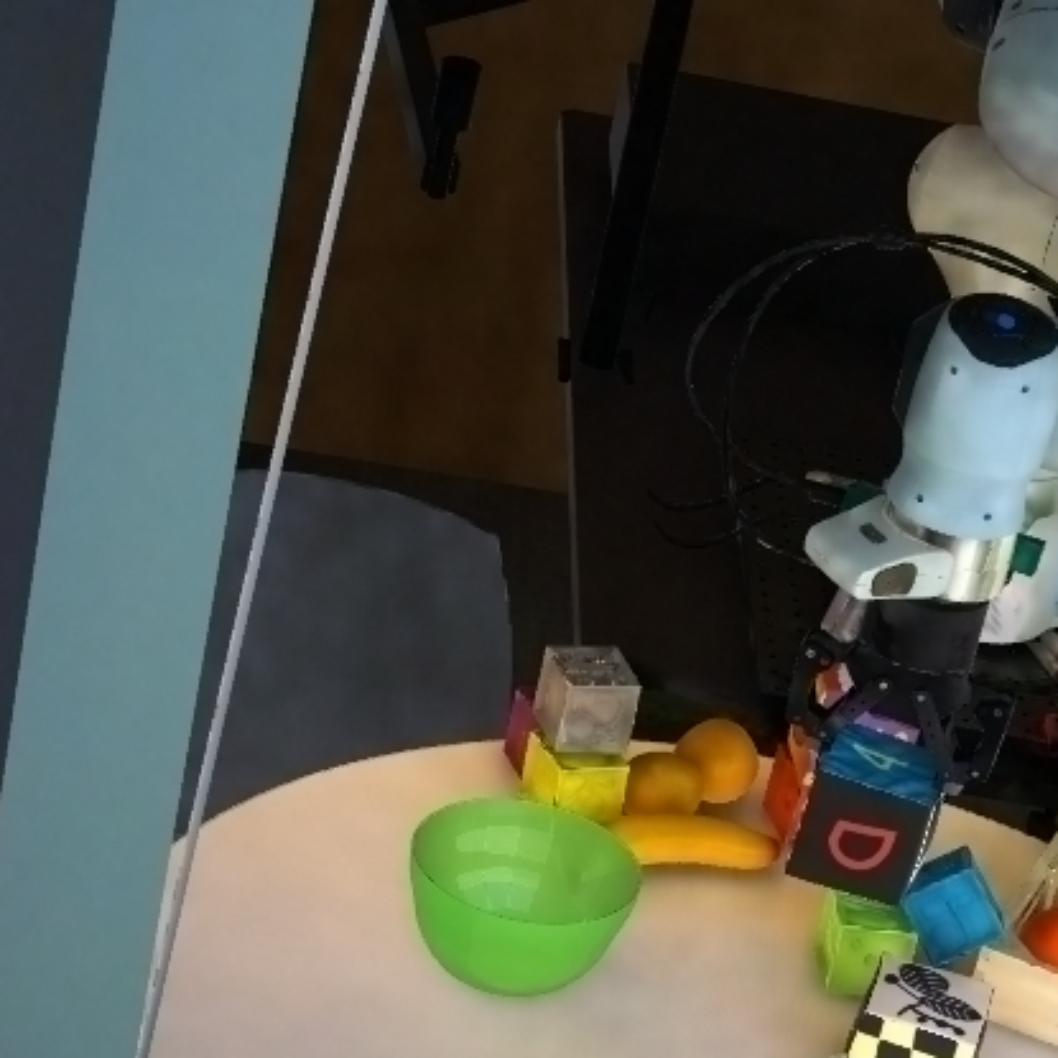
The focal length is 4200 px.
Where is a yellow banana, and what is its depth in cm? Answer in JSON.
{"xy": [636, 829], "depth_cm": 291.9}
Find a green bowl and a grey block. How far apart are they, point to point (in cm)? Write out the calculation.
Green bowl: at (488, 911), depth ≈ 283.2 cm
Grey block: at (569, 702), depth ≈ 293.1 cm
Offset across the image ≈ 14.8 cm
Depth offset = 293.1 - 283.2 = 9.9 cm
Straight-line distance = √(offset across the image² + depth offset²) = √(14.8² + 9.9²) = 17.8 cm
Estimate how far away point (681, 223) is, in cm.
385.8
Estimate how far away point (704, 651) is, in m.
3.309
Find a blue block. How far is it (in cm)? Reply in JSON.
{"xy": [944, 901], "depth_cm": 283.8}
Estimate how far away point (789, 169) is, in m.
3.997
